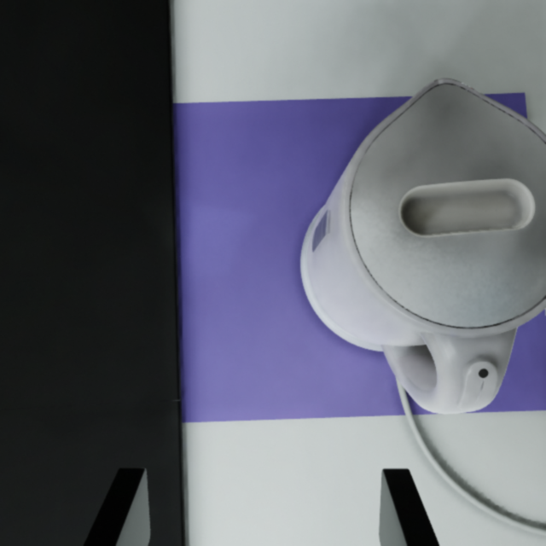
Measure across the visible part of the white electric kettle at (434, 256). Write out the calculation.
True span ≈ 17.0 cm
Opposite edges: (382, 349), (516, 111)
Apparent span = √((516 - 382)² + (349 - 111)²) = 273 px
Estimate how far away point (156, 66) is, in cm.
45.6
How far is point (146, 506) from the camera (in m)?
0.139
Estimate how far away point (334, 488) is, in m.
0.422
